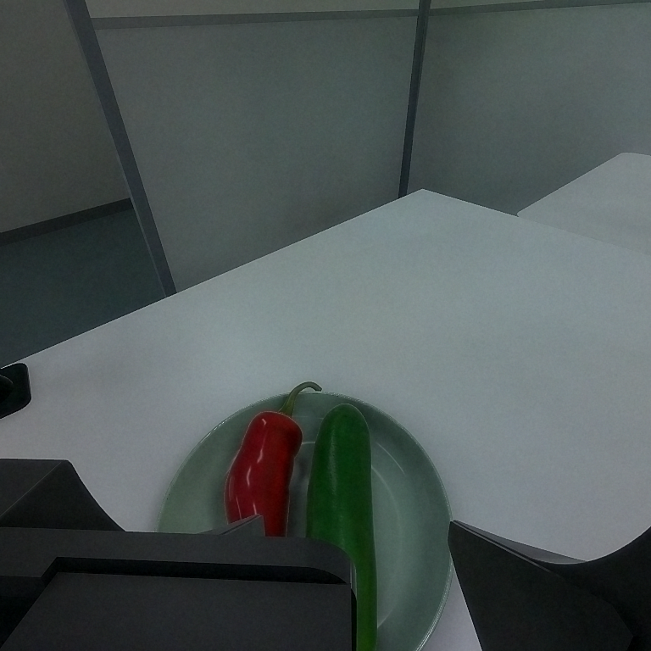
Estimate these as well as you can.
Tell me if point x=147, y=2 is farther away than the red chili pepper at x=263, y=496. Yes.
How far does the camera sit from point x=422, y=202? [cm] 71.2 cm.
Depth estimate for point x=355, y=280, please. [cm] 50.7 cm.
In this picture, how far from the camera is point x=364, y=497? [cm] 23.3 cm.
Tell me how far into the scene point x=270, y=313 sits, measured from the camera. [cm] 45.8 cm.
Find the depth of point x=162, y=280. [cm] 100.3 cm.
